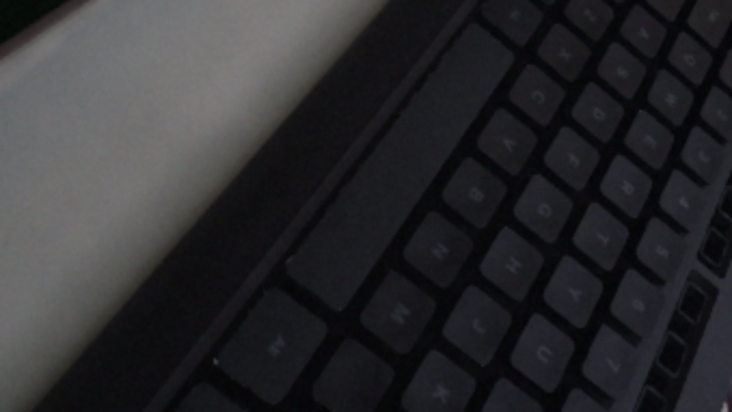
Input: I want the one farther from the camera, the surface at column 348, row 264 or the surface at column 620, row 249.
Output: surface at column 620, row 249
Input: The surface at column 76, row 372 from the surface at column 620, row 249, distance? (in inches)
Output: 5.6
Input: depth of the surface at column 372, row 171
(in inches)
Output: 5.3
Input: From the camera, how far is the surface at column 333, row 296? (in inches)
Output: 5.0
Input: I'm checking: the surface at column 76, row 372 further than 10 inches from the camera? True or false?
Output: false
Input: Where along the depth axis is the surface at column 562, row 262, counting from the camera? (in inches)
Output: 5.7
Input: How far from the camera would you say the surface at column 346, row 186 is? (in inches)
Output: 5.2
Input: what is distance between the surface at column 333, row 296 and the surface at column 562, row 262
(in inches)
Output: 2.6
